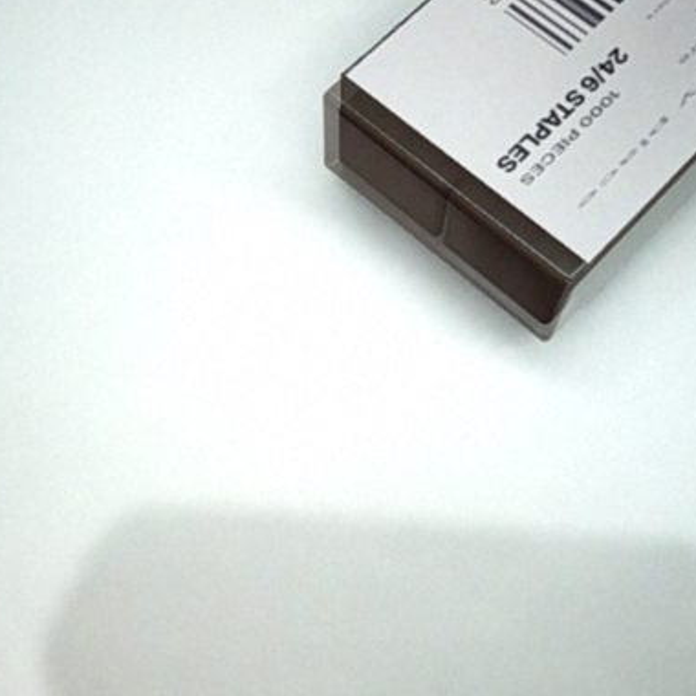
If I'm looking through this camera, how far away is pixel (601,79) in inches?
5.4in.
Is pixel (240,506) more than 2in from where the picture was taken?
Yes.
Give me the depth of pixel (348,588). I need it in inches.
5.0in.
